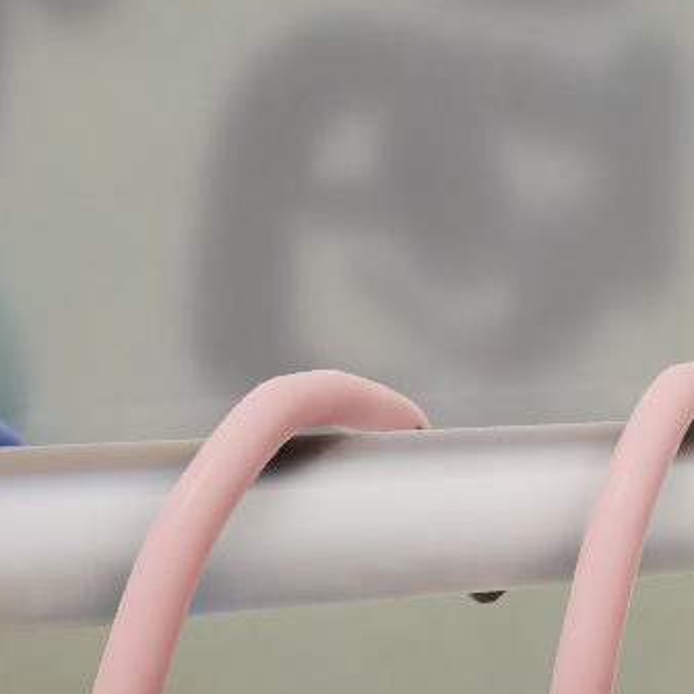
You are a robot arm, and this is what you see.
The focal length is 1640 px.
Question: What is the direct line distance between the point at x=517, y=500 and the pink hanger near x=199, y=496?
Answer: ~2.5cm

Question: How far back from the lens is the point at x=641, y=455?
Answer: That's 11.8cm.

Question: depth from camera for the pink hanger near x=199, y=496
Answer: Its depth is about 10.6cm.

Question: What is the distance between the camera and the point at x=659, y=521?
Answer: About 12.3cm from the camera.

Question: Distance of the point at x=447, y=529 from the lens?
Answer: I'd estimate 11.7cm.

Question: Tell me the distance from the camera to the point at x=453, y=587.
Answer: Close to 12.0cm.

